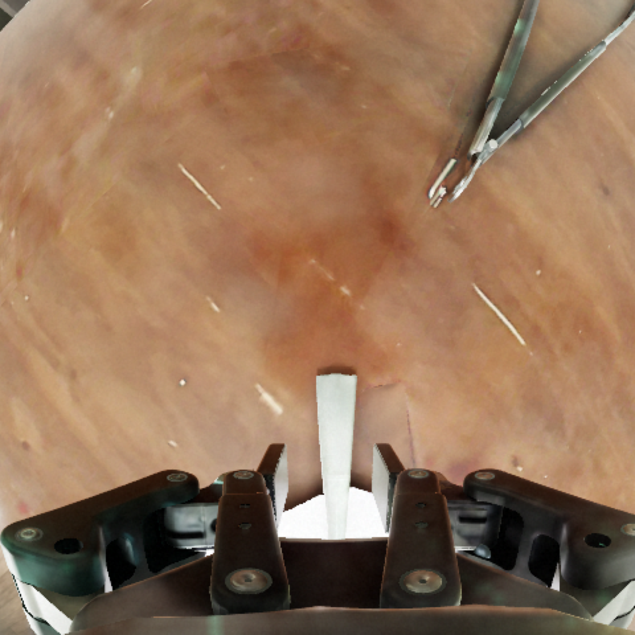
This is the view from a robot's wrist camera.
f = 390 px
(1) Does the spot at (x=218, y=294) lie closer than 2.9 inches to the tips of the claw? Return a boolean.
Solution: False
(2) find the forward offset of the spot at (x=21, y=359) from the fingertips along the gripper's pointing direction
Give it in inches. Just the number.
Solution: 2.1
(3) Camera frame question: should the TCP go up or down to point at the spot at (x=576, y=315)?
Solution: up
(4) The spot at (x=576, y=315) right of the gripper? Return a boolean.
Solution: True
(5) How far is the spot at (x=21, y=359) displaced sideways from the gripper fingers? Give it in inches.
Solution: 8.0 left
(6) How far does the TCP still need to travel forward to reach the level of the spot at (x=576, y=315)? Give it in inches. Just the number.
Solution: 1.8
